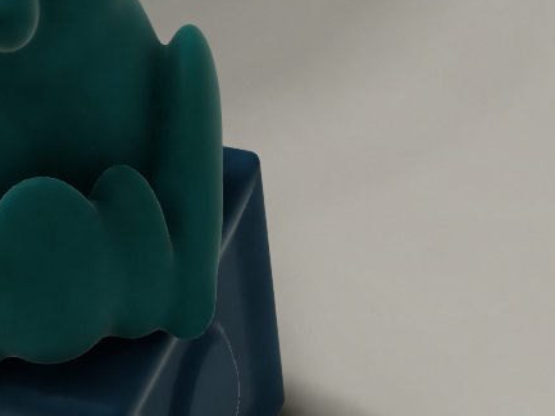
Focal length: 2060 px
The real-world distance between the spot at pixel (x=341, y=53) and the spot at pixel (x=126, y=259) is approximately 6 inches.
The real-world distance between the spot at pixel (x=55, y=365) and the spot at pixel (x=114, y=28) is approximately 2 inches.
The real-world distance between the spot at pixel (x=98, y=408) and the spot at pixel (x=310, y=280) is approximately 4 inches.
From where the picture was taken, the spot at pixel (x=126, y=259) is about 10 inches away.
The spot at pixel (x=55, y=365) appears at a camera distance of 11 inches.
